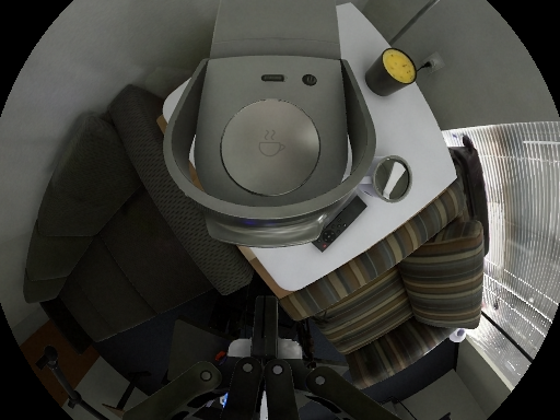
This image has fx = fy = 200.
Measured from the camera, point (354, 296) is 0.780 m away.
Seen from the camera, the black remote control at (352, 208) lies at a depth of 0.438 m.
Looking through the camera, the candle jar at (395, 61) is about 0.292 m away.
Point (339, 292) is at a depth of 0.560 m.
